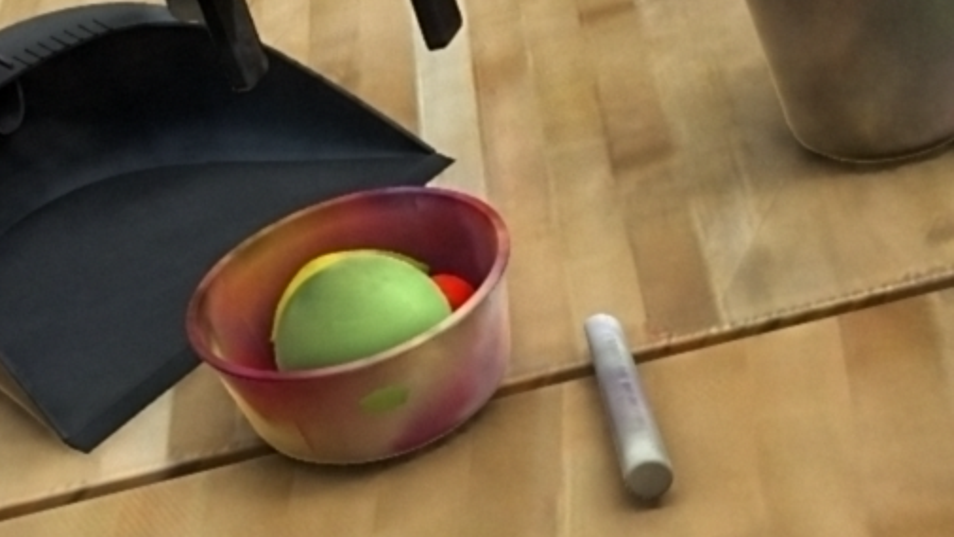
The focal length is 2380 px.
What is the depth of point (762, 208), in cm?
91.1
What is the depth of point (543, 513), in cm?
78.9
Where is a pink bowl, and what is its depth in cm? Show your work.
Position in the image: (452, 354)
Edges: (219, 375), (506, 280)
Size in pixels = sqrt((506 - 219)^2 + (375 - 280)^2) = 302 px
Physical size ≈ 10.5 cm
Distance = focal length * physical size / size in pixels = 2380 * 10.5 / 302 = 82.7 cm
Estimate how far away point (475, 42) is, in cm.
111.7
